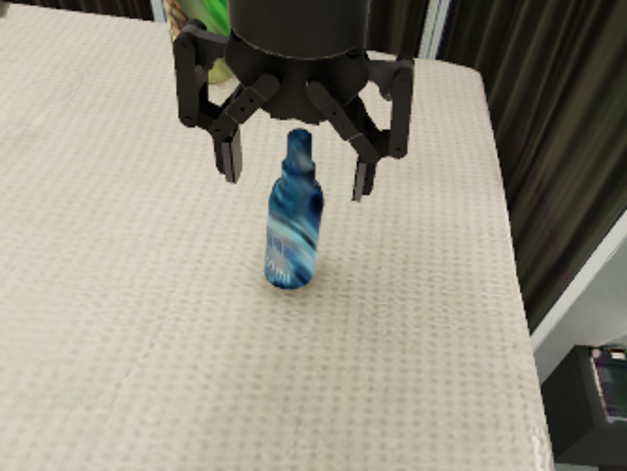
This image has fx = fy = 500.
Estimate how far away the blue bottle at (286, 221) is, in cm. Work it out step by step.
True size ≈ 4.1 cm
Endpoints: (266, 219), (320, 226)
Apparent size = √((320 − 266)² + (226 − 219)²) = 54 px
Distance = focal length × true size ÷ apparent size = 500 × 4.1 ÷ 54 = 38.0 cm
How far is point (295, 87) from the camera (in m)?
0.294
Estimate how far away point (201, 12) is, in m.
0.522
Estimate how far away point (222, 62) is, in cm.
57.4
